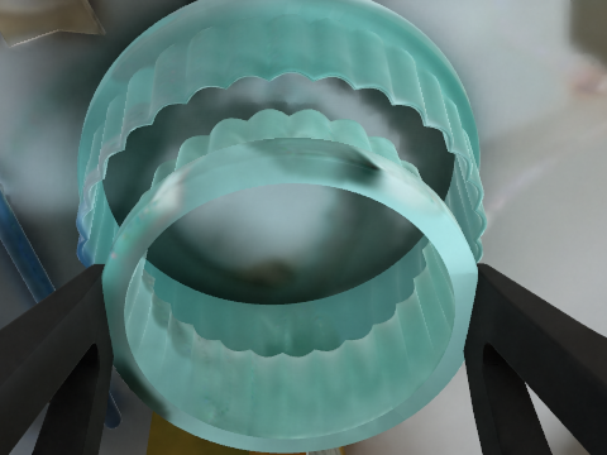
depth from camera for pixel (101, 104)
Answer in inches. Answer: It's 5.8 in away.
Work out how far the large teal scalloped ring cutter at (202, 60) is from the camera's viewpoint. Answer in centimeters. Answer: The depth is 12.8 cm.
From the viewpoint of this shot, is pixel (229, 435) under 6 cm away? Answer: no
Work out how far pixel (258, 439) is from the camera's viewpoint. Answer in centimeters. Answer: Pixel (258, 439) sits about 14.3 cm away.
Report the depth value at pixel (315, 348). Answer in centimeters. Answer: Somewhere near 17.4 cm.
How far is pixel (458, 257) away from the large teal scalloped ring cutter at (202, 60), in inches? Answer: Straight line: 2.2 in.
